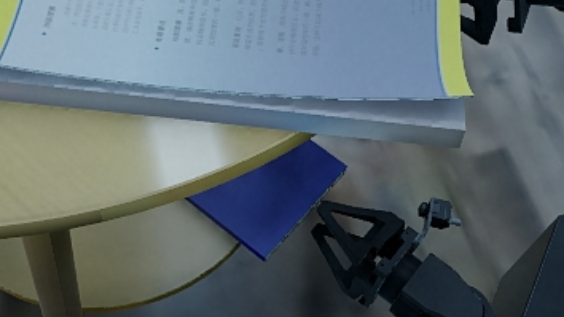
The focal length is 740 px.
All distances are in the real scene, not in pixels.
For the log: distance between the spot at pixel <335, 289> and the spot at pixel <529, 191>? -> around 36.2 cm
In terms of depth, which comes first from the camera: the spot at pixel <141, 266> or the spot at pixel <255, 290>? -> the spot at pixel <141, 266>
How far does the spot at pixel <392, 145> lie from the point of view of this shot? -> around 120.2 cm
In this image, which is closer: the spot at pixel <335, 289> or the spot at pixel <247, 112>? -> the spot at pixel <247, 112>
